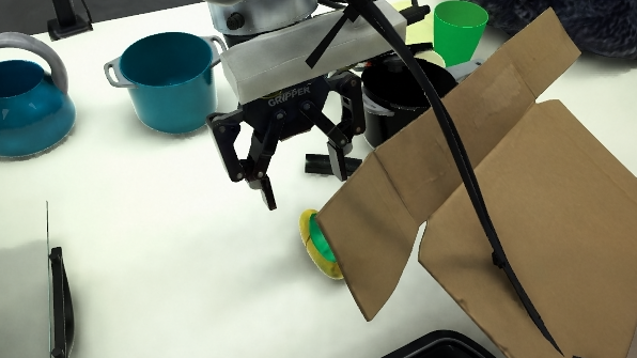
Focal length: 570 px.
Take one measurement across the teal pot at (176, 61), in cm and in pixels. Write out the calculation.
Physical span ≈ 13.0 cm
Edge pixels: (105, 75), (215, 86)
Span in pixels = sqrt((215 - 105)^2 + (86 - 75)^2) = 111 px
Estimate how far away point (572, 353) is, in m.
0.368
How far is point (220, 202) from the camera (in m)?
0.643
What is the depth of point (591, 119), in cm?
78.3
